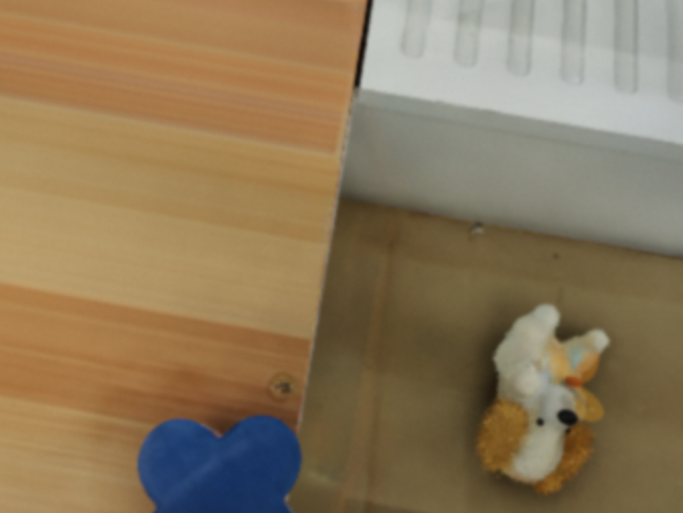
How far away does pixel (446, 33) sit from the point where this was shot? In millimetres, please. Approximately 236 millimetres
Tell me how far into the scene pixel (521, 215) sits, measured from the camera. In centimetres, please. Approximately 32.0 centimetres
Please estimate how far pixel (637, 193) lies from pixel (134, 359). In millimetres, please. Approximately 203 millimetres
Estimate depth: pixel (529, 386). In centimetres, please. Approximately 26.3 centimetres
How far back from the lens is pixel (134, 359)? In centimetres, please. Approximately 19.4 centimetres
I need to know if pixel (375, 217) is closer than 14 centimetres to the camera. No
